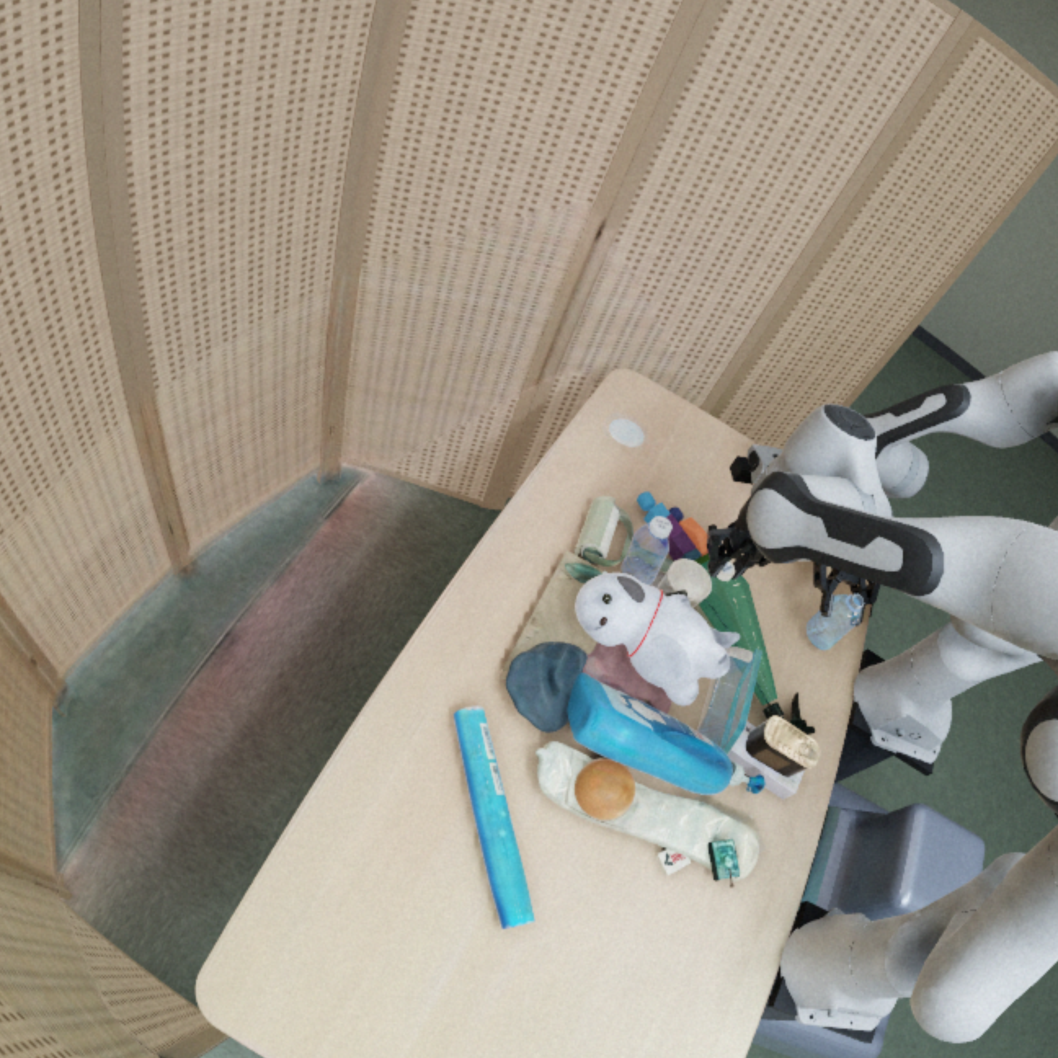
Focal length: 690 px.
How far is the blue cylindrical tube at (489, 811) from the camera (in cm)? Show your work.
Real size ≈ 28.6 cm
Edge pixels: (464, 708), (518, 925)
Apparent size = √((518 − 464)² + (925 − 708)²) = 224 px
Distance = focal length × real size / apparent size = 690 × 28.6 / 224 = 88.1 cm
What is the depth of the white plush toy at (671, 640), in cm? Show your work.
Real size ≈ 22.1 cm
Edge pixels: (592, 578), (718, 677)
Apparent size = √((718 − 592)² + (677 − 578)²) = 160 px
Distance = focal length × real size / apparent size = 690 × 22.1 / 160 = 95.3 cm
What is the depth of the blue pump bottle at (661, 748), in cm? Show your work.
Real size ≈ 24.6 cm
Edge pixels: (568, 701), (729, 782)
Apparent size = √((729 − 568)² + (782 − 701)²) = 180 px
Distance = focal length × real size / apparent size = 690 × 24.6 / 180 = 94.3 cm
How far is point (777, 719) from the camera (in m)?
0.971
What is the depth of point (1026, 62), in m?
0.814
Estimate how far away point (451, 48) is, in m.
0.872
